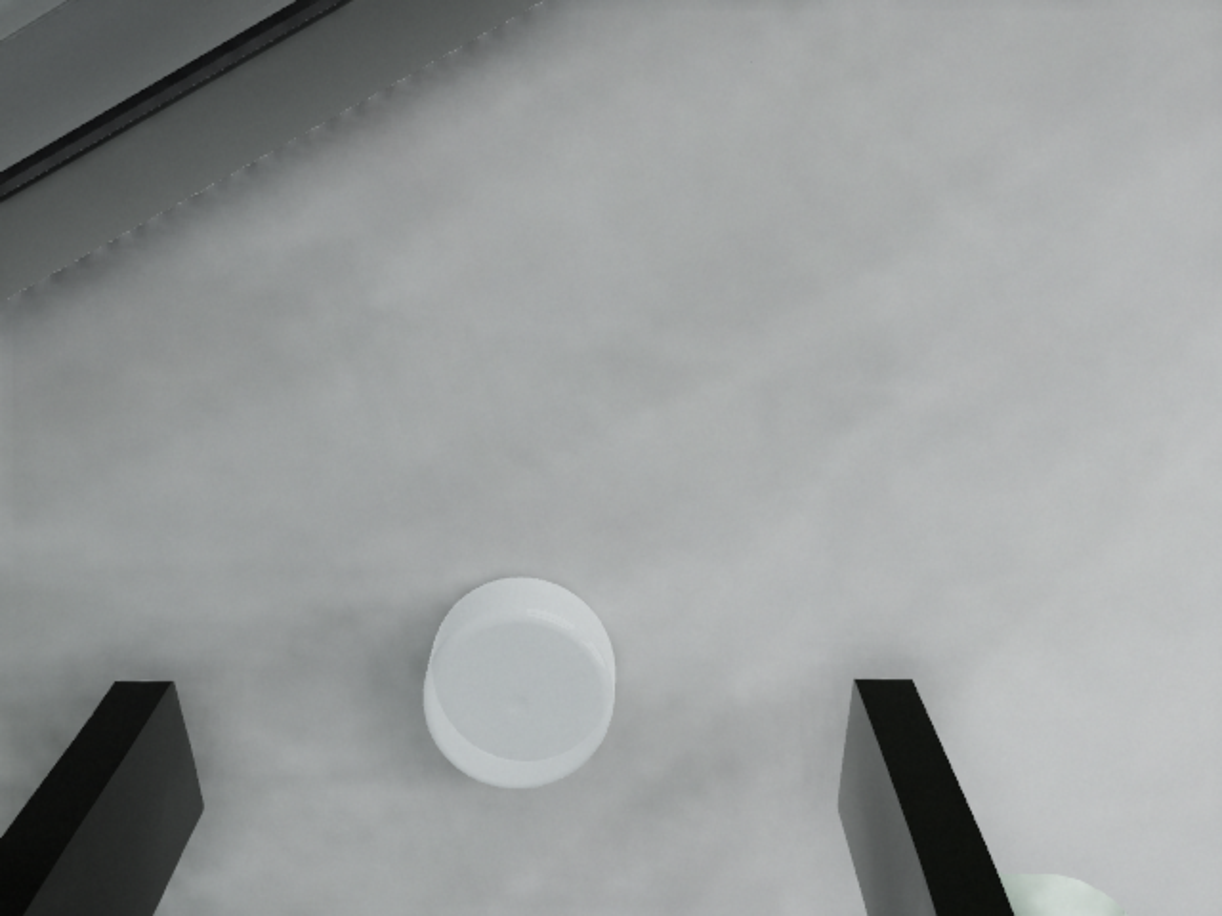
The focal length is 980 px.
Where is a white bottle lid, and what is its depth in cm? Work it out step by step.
Pixel: (548, 645)
Edges: (519, 578), (519, 788)
Span in the image = 788 - 578 = 210 px
Actual span ~ 2.9 cm
Distance = focal length * actual span / span in the image = 980 * 2.9 / 210 = 13.5 cm
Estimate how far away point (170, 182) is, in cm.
8.6
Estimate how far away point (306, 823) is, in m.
0.147
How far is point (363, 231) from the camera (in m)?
0.119
